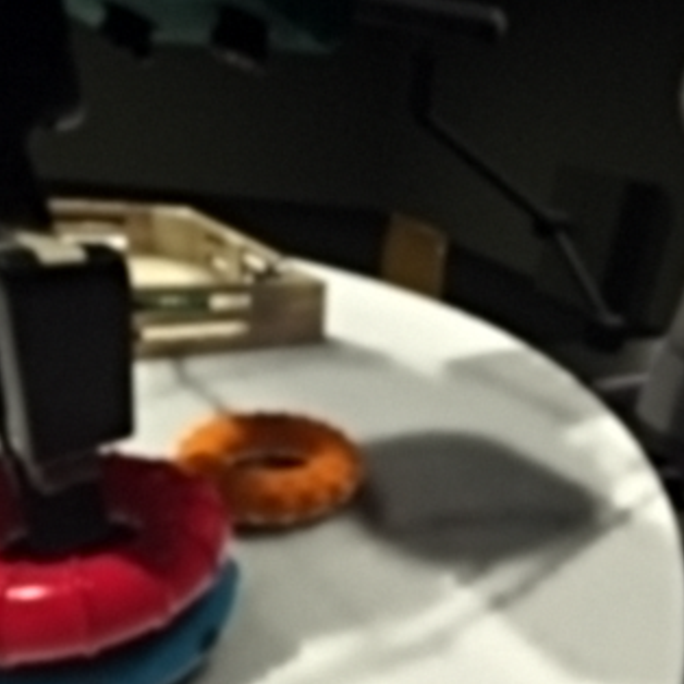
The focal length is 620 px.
> what is distance of the orange ring at (242, 502) to the camera
In inches, please. Roughly is fine. Digits only.
11
> What is the distance between the camera and the wooden box at (153, 255), in inches? Roughly is fine. Digits only.
29
> Depth to the spot at pixel (140, 380), please. In inches, please. Roughly is fine. Digits only.
17
> Distance of the spot at pixel (31, 480) from camera < 6 inches?
No
> Give the depth of the spot at pixel (362, 358) relative to the camera. In inches, please. Roughly is fine. Digits only.
20
> Given 7 inches, is the spot at pixel (547, 475) nearer the camera than that?
No
> Say the depth of the spot at pixel (258, 637). In inches, please. Roughly is fine. Digits only.
9
> Given the spot at pixel (99, 571) and the spot at pixel (290, 645), return the one farther from the camera.
spot at pixel (290, 645)
